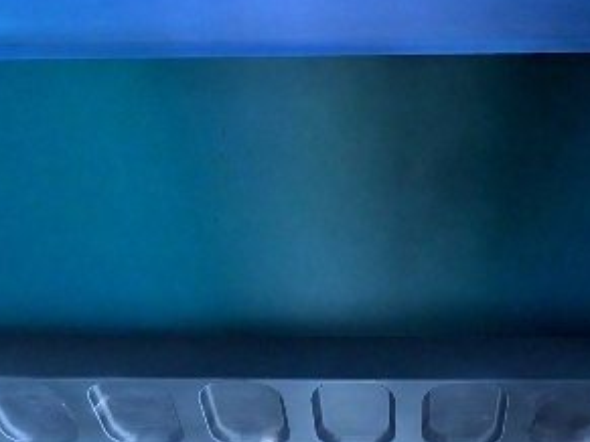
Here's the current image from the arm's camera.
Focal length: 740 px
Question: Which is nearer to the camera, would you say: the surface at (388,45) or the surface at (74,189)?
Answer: The surface at (388,45).

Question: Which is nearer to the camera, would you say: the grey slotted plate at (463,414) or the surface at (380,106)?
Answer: The surface at (380,106).

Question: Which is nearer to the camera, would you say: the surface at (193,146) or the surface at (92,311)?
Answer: The surface at (193,146).

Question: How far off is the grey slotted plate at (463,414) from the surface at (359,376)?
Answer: ~2.4cm.

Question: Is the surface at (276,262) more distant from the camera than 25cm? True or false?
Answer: False.

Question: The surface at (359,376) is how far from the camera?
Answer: ~12.5cm.

